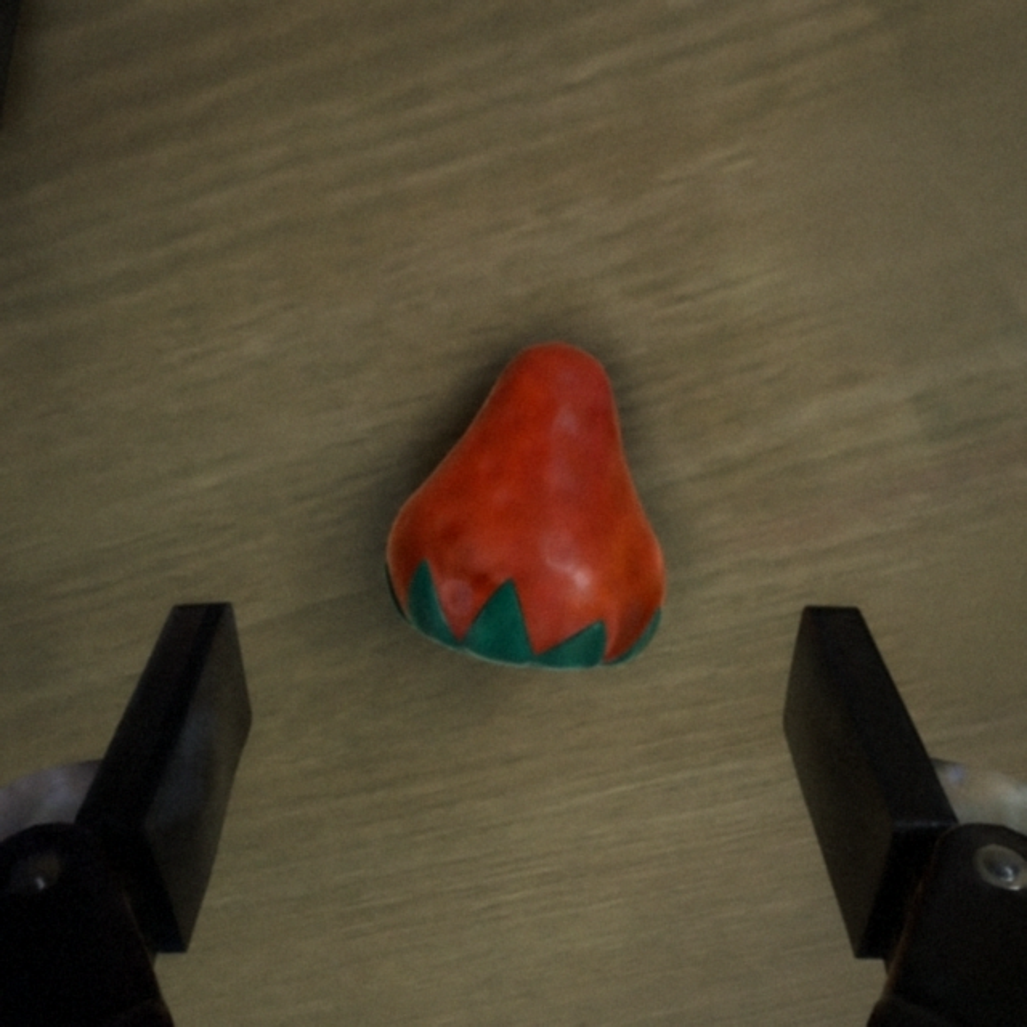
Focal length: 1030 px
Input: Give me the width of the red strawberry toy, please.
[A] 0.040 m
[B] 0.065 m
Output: A
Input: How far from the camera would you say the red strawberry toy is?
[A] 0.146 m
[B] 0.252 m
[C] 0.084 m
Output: A
